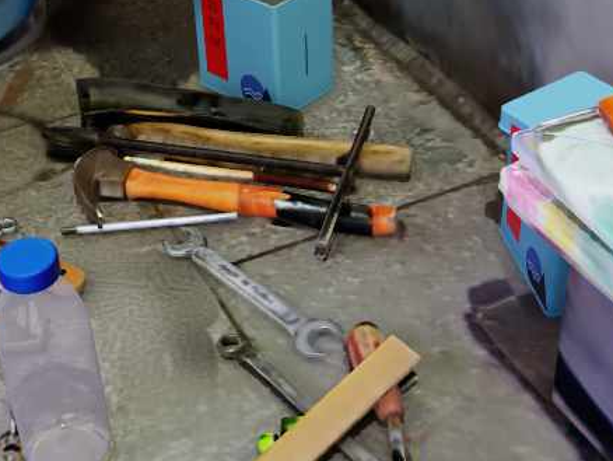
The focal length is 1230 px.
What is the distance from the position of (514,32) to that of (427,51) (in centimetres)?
15.8

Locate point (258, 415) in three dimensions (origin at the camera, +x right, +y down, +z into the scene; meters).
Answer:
(-0.035, 0.134, 0.894)

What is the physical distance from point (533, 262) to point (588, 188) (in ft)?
0.828

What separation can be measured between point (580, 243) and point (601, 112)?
0.286ft

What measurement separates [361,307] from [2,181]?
0.378 m

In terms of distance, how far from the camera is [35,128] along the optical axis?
1208mm

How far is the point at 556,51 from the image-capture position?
1060mm

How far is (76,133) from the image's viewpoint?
112.7cm

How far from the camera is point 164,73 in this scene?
1.279m

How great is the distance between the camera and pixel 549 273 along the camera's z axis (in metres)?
0.946

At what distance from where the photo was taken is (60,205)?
110.5cm

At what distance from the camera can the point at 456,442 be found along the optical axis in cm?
87.0

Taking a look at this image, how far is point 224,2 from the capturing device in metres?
1.163

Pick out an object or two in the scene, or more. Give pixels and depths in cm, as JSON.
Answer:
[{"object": "silver open-end wrench", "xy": [298, 321], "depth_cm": 96.2}]

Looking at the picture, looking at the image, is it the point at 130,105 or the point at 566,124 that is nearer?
the point at 566,124

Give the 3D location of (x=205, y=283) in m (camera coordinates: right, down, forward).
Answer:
(-0.084, 0.044, 1.013)
